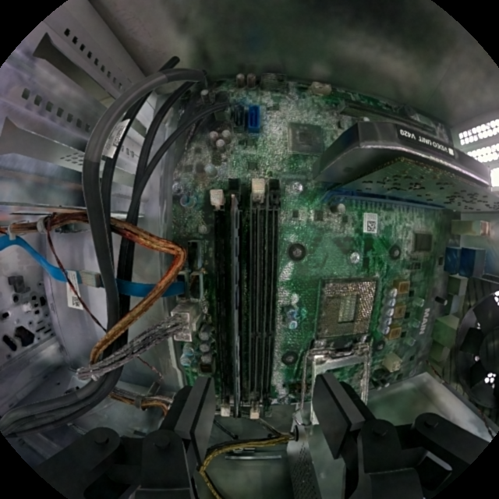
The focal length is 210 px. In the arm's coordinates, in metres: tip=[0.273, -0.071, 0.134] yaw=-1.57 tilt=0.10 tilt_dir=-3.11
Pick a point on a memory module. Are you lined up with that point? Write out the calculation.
Memory module: at (235, 253)
Going straight down, the gripper lands at: (260, 345)
Error right in the image ≈ -0.014 m
Error up in the image ≈ 0.062 m
Image right, in the arm's axes = (cos(yaw), sin(yaw)) = (cos(-1.57), sin(-1.57)) = (0.001, -1.000)
Image up, in the arm's axes = (-sin(yaw), cos(yaw)) = (1.000, 0.001)
Move = error right * image right + error up * image up = -0.014 * (0.001, -1.000) + 0.062 * (1.000, 0.001) = (0.062, 0.014) m
New position = tip + move = (0.273, -0.071) + (0.062, 0.014) = (0.335, -0.057) m
Length of the move = sqrt(0.062^2 + 0.014^2) = 0.064 m
Lined up (within 0.02 m)? 0.064 >= 0.02, so no
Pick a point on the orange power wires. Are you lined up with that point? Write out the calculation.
Orange power wires: at (139, 310)
Going straight down, the gripper lands at: (260, 345)
Error right in the image ≈ -0.058 m
Error up in the image ≈ 0.038 m
Image right, in the arm's axes = (cos(yaw), sin(yaw)) = (cos(-1.57), sin(-1.57)) = (0.001, -1.000)
Image up, in the arm's axes = (-sin(yaw), cos(yaw)) = (1.000, 0.001)
Move = error right * image right + error up * image up = -0.058 * (0.001, -1.000) + 0.038 * (1.000, 0.001) = (0.038, 0.058) m
New position = tip + move = (0.273, -0.071) + (0.038, 0.058) = (0.311, -0.013) m
Length of the move = sqrt(0.038^2 + 0.058^2) = 0.069 m
Lined up (within 0.02 m)? 0.069 >= 0.02, so no
